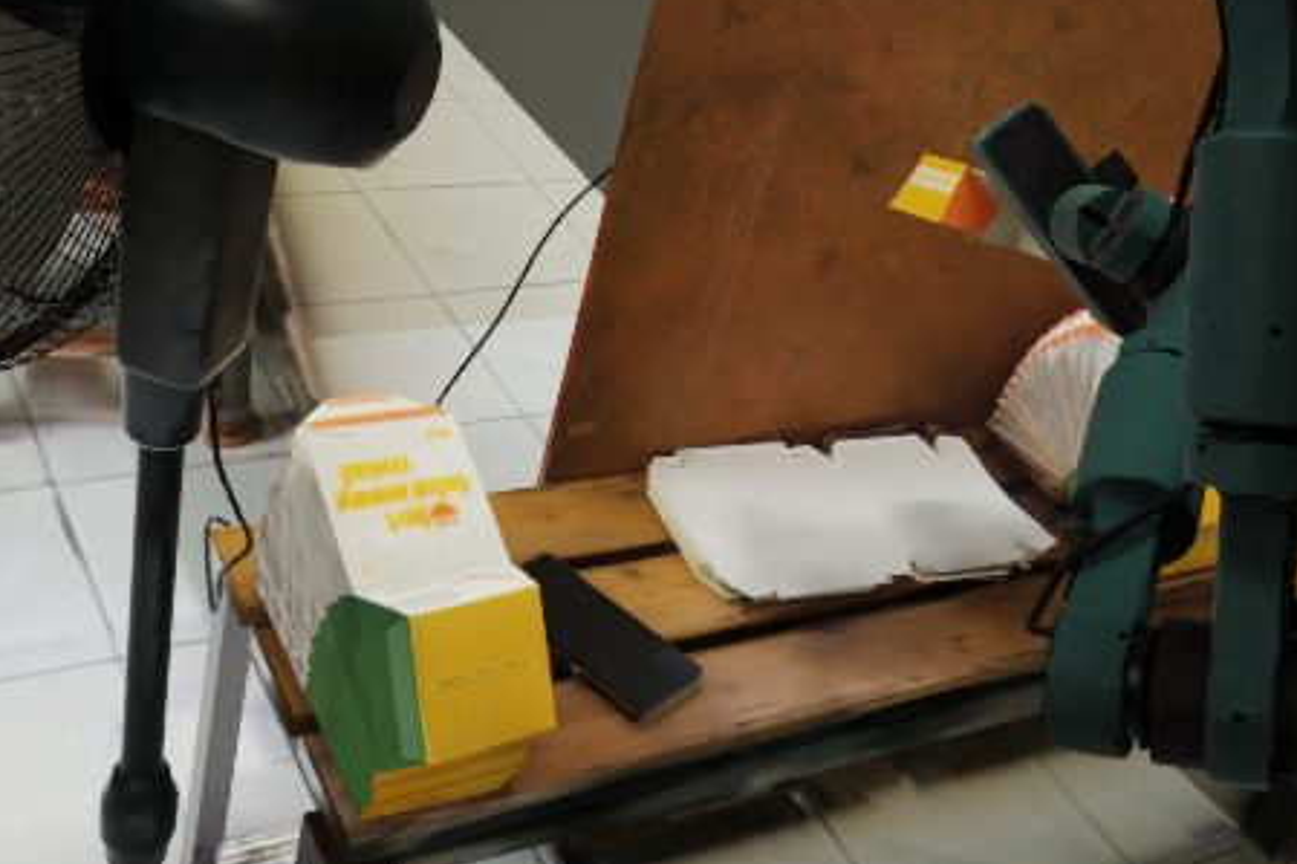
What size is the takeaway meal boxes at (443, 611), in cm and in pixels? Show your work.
Real size ≈ 23.8 cm
Edges: (395, 396), (475, 750)
Apparent size = √((475 - 395)² + (750 - 396)²) = 363 px
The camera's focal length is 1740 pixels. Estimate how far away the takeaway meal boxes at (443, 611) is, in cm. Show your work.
Depth = focal length × real size / apparent size = 1740 × 23.8 / 363 = 114.1 cm
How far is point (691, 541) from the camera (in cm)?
140.0
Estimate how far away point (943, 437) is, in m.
1.619
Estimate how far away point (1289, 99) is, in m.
0.678
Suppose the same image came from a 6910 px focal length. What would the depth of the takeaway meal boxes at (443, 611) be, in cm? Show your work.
Depth = focal length × real size / apparent size = 6910 × 23.8 / 363 = 453.1 cm
